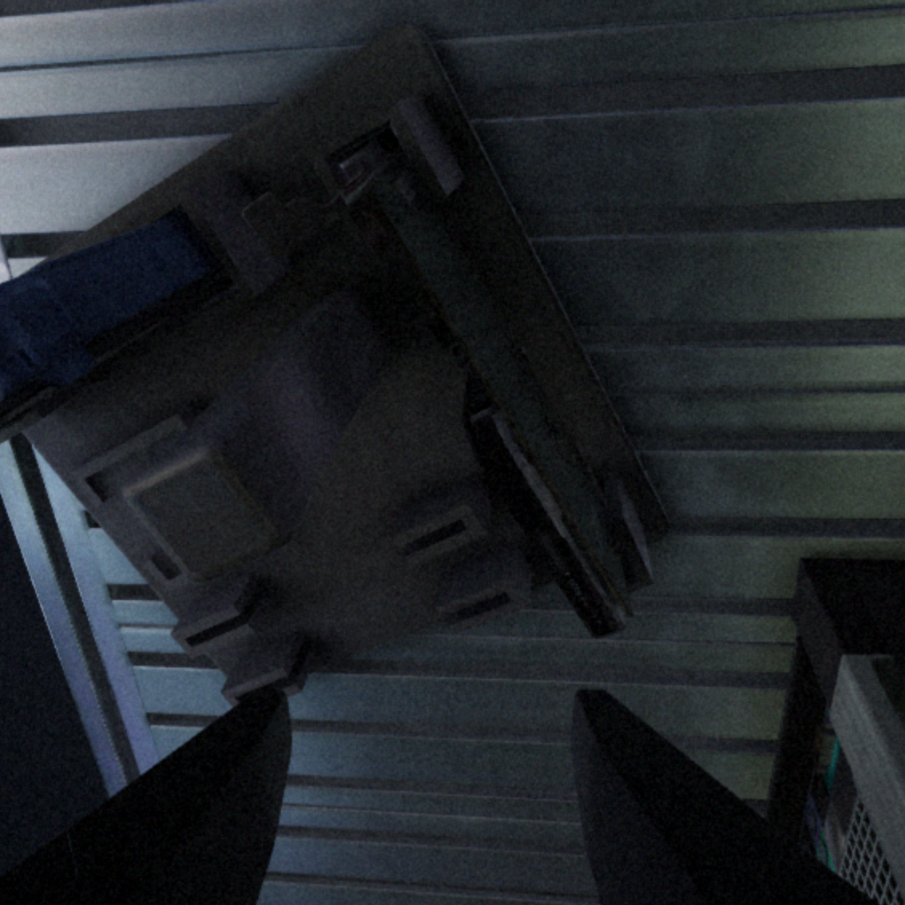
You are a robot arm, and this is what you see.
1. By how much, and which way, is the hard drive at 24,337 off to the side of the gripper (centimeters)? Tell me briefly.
Just about 8.6 cm to the left.
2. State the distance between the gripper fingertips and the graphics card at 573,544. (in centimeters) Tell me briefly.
About 13.2 cm from the graphics card at 573,544.
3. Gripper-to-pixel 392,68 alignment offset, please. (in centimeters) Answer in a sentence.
Shift 1.6 cm to the left and 8.1 cm up.
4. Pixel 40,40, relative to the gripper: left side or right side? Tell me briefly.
From what I can see, left.
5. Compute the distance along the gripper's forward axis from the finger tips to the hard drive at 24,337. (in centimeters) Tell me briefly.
7.7 cm in the pointing direction.
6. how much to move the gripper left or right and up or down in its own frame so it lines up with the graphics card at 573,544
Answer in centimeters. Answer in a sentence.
The alignment correction needed for the graphics card at 573,544 in gripper coordinates is 3.9 cm to the right and 4.6 cm down.
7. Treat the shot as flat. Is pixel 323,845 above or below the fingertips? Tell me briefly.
In the shot, pixel 323,845 is below the fingertips.
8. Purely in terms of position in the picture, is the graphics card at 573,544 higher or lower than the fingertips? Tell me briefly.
The graphics card at 573,544 is higher in the picture.
